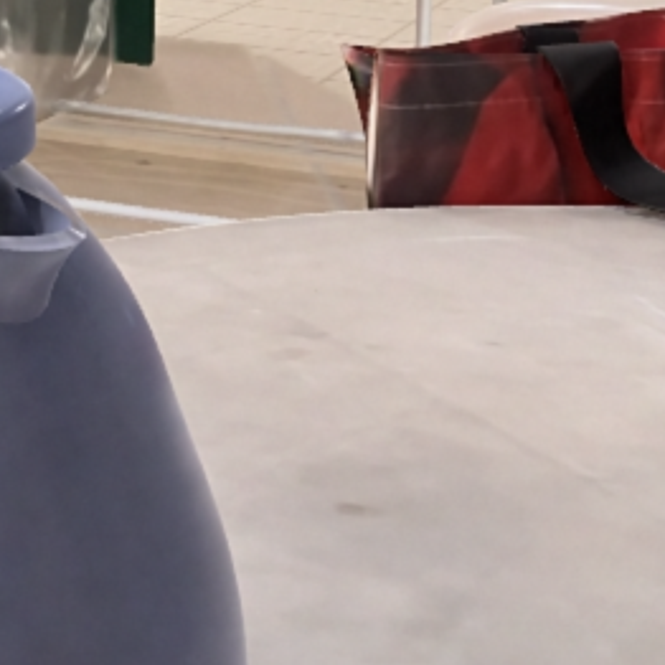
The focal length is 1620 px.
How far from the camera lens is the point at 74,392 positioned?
24.5 centimetres

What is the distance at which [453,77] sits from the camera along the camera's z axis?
836mm

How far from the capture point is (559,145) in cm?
84.7

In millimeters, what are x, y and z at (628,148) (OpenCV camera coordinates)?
(154, -96, 849)

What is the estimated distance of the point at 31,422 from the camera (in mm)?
237

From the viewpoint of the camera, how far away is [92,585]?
0.796 feet

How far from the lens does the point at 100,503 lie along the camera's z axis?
9.67 inches

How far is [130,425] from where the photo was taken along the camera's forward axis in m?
0.26

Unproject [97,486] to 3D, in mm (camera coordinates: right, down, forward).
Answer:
(-36, 23, 246)

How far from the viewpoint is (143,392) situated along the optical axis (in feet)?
0.86

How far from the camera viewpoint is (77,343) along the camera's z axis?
0.25 meters
